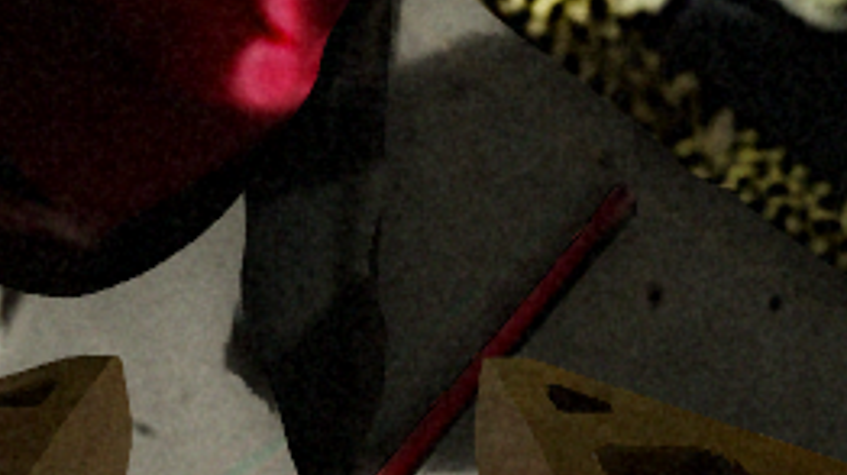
**Question:** I need to line up with the shiny red cloth at pixel x=160, y=33. How far sideways?
**Answer:** 17 mm to the left

**Question:** how far left or right do the fingers have to go to be in line with the thin red strip at pixel x=602, y=231
**Answer:** 43 mm to the right

**Question:** Depth of the thin red strip at pixel x=602, y=231 from the viewer?
**Answer:** approximately 127 mm

